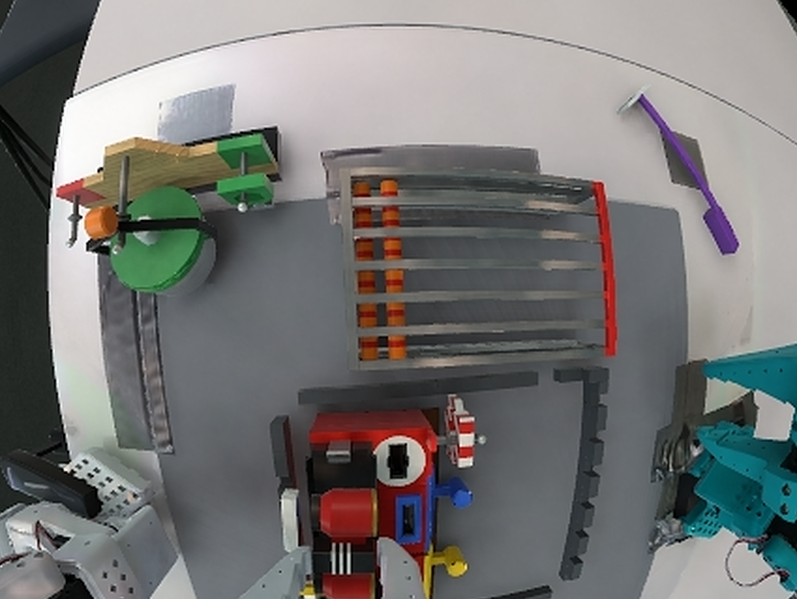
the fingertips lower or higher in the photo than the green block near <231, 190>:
lower
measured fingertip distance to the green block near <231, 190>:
0.169 metres
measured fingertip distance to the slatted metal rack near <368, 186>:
0.163 metres
